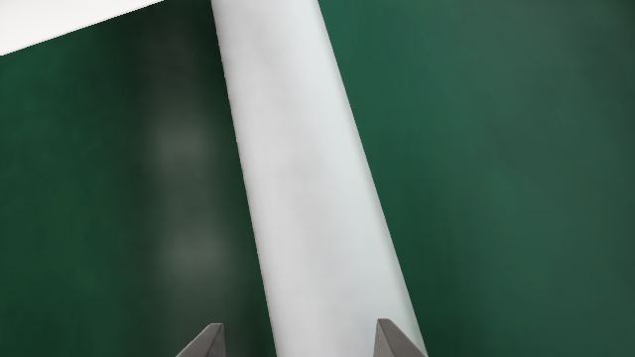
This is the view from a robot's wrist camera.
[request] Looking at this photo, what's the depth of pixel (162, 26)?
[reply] 19.2 cm
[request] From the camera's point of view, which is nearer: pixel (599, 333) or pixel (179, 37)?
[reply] pixel (599, 333)
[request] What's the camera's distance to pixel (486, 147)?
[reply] 18.5 cm
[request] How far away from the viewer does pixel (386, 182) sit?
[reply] 17.7 cm
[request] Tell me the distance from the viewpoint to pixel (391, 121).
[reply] 18.9 cm
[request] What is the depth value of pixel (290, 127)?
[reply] 17.1 cm
